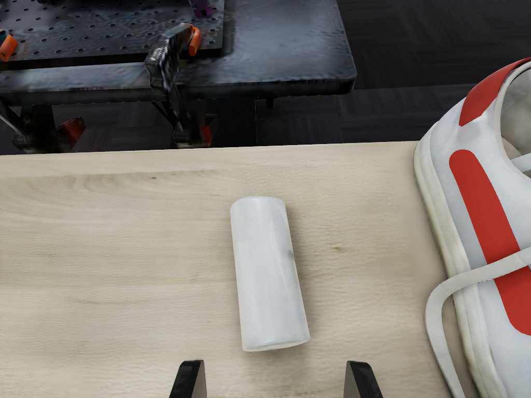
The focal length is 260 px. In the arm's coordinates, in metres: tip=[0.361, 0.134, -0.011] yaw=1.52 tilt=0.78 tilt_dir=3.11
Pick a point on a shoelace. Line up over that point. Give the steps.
Shoelace: at (435, 339)
Going straight down, the gripper lands at: (271, 361)
Offset right in the image ≈ 0.089 m
Offset up in the image ≈ 0.011 m
Image right, in the arm's axes = (cos(yaw), sin(yaw)) = (cos(1.52), sin(1.52)) = (0.051, 0.999)
Image up, in the arm's axes = (-sin(yaw), cos(yaw)) = (-0.999, 0.051)
Move = offset right · image right + offset up · image up = 0.089 · (0.051, 0.999) + 0.011 · (-0.999, 0.051) = (-0.006, 0.089) m
New position = tip + move = (0.361, 0.134) + (-0.006, 0.089) = (0.355, 0.223) m
Distance to move = √((-0.006)² + 0.089²) = 0.089 m
Lined up before moving (within 0.02 m)? 0.089 ≥ 0.02, so no
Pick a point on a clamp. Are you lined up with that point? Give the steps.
Clamp: at (189, 117)
Going straight down, the gripper lands at: (271, 361)
Offset right in the image ≈ -0.098 m
Offset up in the image ≈ 0.250 m
Image right, in the arm's axes = (cos(yaw), sin(yaw)) = (cos(1.52), sin(1.52)) = (0.051, 0.999)
Image up, in the arm's axes = (-sin(yaw), cos(yaw)) = (-0.999, 0.051)
Move = offset right · image right + offset up · image up = -0.098 · (0.051, 0.999) + 0.250 · (-0.999, 0.051) = (-0.255, -0.085) m
New position = tip + move = (0.361, 0.134) + (-0.255, -0.085) = (0.106, 0.049) m
Distance to move = √((-0.255)² + (-0.085)²) = 0.269 m
Lined up (within 0.02 m)? 0.269 ≥ 0.02, so no
